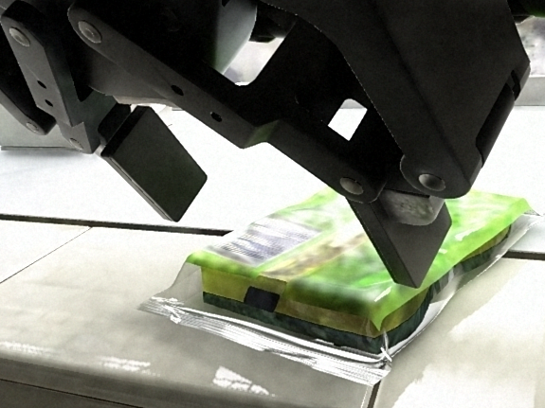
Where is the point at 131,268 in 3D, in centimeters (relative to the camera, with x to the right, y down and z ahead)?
(-5.7, 2.6, 22.9)

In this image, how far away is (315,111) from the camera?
0.380 ft

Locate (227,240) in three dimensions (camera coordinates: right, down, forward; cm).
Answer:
(-1.6, 1.3, 20.6)

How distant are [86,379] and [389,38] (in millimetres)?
130

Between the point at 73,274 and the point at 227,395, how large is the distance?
4.13 inches

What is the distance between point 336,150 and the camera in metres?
0.108

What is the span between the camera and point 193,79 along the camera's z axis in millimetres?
104

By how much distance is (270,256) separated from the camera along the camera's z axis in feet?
0.629

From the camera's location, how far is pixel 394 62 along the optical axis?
8.0 centimetres

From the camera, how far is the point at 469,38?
3.50 inches

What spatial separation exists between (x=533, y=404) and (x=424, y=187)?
2.94 inches

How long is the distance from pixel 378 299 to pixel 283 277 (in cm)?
3.2

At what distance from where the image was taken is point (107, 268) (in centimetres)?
23.0

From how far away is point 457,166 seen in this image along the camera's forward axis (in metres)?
0.091

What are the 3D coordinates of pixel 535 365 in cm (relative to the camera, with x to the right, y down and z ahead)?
(7.0, 4.3, 15.5)

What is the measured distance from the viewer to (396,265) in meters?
0.138

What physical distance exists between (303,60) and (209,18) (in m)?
0.020
